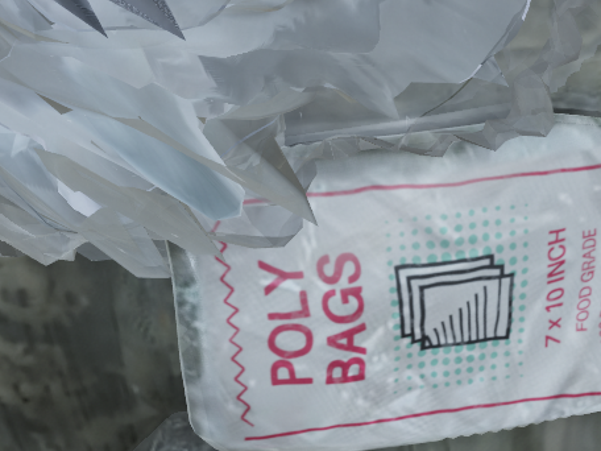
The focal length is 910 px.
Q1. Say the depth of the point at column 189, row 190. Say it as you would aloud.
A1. Two hundred sixty-seven millimetres.

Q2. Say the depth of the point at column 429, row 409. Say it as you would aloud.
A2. Four hundred seventy-five millimetres.

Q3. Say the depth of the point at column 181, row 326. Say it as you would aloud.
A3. Four hundred sixty millimetres.

